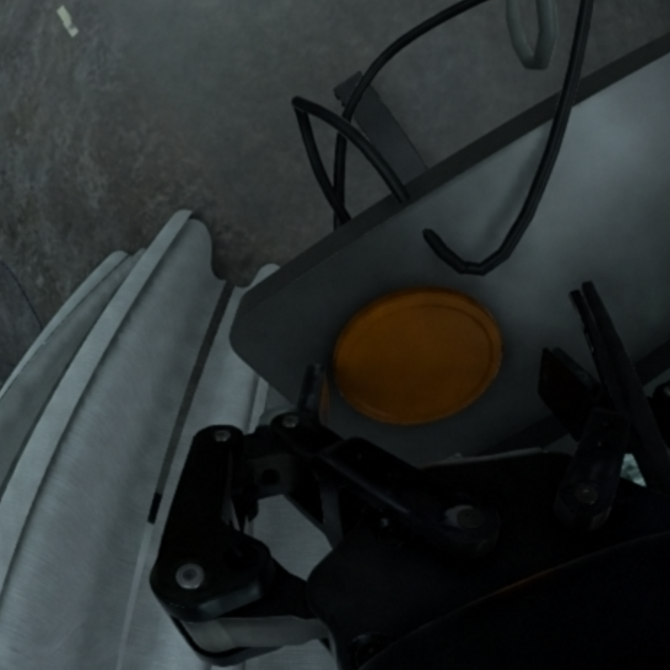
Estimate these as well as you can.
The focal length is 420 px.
Can you tell how far the round orange lid is from the camera in centimeters? Digits only.
16.2

width check, the round orange lid vs 20 cm: is it wider
Nope.

